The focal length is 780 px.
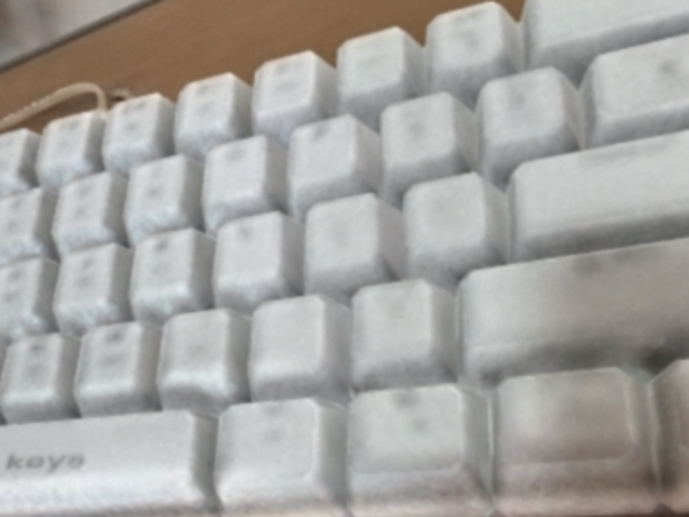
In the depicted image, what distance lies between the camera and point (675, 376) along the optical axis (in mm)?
111

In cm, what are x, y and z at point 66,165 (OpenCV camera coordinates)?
(-6.5, -2.1, 18.3)

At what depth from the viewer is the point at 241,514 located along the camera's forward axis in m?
0.131

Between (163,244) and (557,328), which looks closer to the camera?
(557,328)

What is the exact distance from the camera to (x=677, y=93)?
0.133m

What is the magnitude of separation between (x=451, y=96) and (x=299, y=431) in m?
0.069

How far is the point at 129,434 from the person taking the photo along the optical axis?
0.457ft

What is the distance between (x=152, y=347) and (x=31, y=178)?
66 mm

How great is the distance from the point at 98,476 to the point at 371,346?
0.055 metres

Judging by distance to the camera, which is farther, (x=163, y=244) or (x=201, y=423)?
(x=163, y=244)

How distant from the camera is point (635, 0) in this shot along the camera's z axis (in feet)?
0.477

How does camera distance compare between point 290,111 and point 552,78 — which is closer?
point 552,78

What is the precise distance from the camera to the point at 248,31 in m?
0.248

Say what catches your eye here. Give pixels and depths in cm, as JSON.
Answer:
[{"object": "keyboard cable", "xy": [66, 94], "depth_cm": 25.2}]

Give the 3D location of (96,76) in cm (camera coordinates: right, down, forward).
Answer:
(-8.3, -6.0, 26.4)

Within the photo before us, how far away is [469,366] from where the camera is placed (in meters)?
0.126

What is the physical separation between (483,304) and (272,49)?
0.139 m

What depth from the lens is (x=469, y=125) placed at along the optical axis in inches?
6.00
